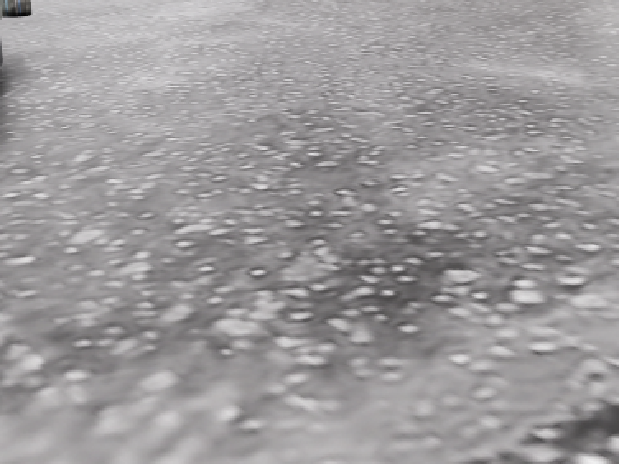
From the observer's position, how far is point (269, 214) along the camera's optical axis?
4.25 inches

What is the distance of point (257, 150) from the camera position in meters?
0.132

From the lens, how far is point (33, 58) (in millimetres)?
201

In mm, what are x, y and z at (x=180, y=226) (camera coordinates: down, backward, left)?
(-1, -104, 15)

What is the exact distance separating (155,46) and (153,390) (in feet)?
0.502

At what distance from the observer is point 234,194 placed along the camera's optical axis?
0.375 ft

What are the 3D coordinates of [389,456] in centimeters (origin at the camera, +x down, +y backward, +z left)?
(1.5, -6.5, -0.5)

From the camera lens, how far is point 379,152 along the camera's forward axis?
0.431 feet

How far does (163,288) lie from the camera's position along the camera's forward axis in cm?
8.9

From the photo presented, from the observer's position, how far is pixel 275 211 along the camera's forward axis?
109 mm

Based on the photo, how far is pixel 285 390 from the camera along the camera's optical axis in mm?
72

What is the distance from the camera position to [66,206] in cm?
11.0

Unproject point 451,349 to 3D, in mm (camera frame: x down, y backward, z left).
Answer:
(10, -79, -11)
